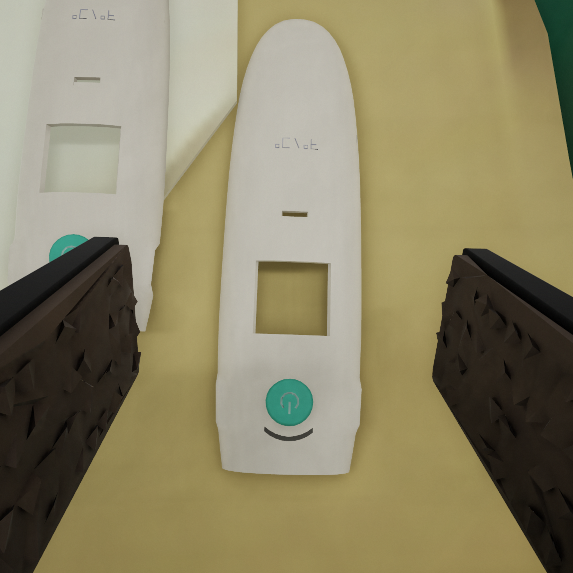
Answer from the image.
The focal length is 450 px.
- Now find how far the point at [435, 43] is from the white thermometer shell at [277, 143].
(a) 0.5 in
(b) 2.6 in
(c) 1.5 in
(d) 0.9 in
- b
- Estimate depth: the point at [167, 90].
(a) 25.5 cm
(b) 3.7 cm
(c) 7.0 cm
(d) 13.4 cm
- d
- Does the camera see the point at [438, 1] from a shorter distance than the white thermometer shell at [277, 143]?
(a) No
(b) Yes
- a
